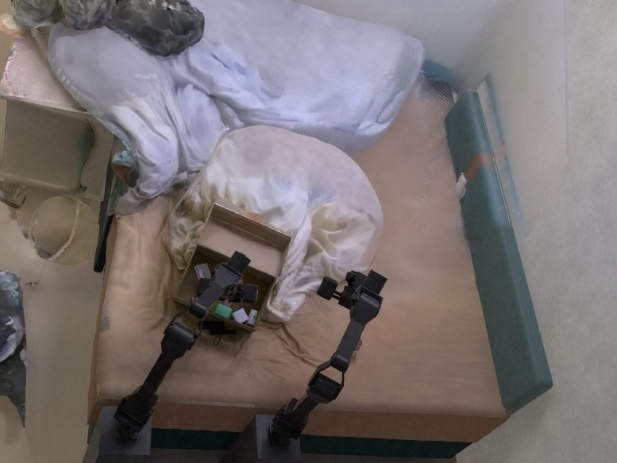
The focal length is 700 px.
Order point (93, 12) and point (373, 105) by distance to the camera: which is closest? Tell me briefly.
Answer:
Going with point (93, 12).
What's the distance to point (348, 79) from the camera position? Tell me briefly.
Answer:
Close to 3.06 metres.
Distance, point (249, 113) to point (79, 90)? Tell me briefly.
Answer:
Just about 0.64 metres.
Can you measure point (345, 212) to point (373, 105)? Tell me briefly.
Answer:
~0.69 metres
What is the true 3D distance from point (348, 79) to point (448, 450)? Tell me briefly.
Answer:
Somewhere around 1.62 metres.
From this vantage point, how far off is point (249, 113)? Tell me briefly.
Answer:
2.71 metres.
